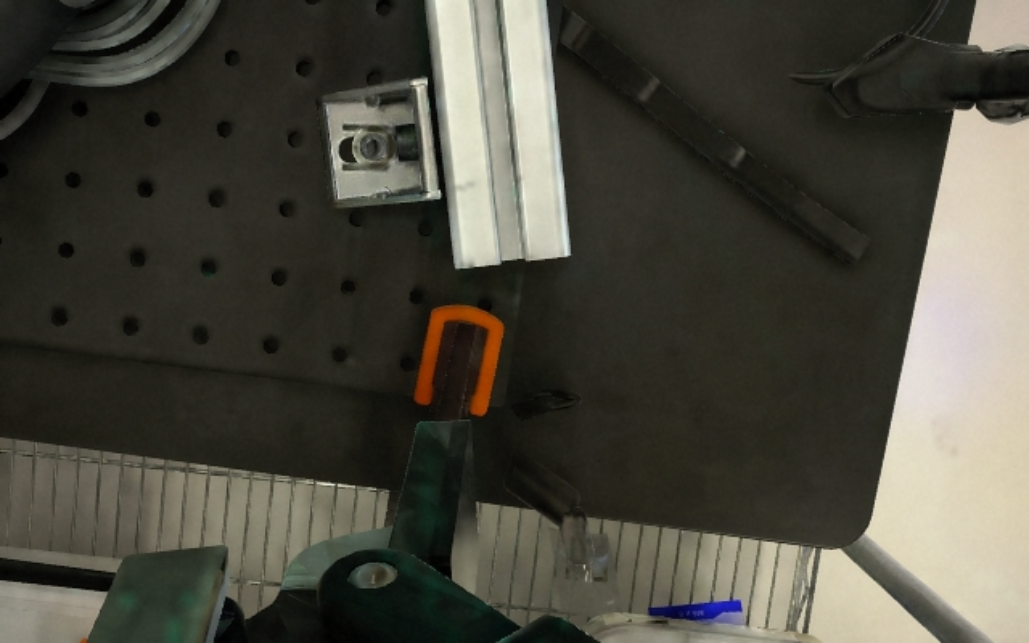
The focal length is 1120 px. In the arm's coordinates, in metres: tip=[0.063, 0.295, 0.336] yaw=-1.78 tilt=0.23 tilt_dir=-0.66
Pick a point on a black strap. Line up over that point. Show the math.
Black strap: pixel (717, 142)
Where the gripper would land: (561, 272)
Offset right in the image: about 0.061 m
Offset up in the image: about 0.048 m
Image right, in the arm's axes = (cos(yaw), sin(yaw)) = (cos(-1.78), sin(-1.78)) = (-0.208, -0.978)
Image up, in the arm's axes = (-sin(yaw), cos(yaw)) = (0.978, -0.208)
Move = offset right * image right + offset up * image up = 0.061 * (-0.208, -0.978) + 0.048 * (0.978, -0.208) = (0.034, -0.070) m
Target = tip + move = (0.063, 0.295) + (0.034, -0.070) = (0.097, 0.225) m
Distance to move = sqrt(0.034^2 + (-0.070)^2) = 0.078 m
Already lined up (within 0.02 m)? 0.078 >= 0.02, so no
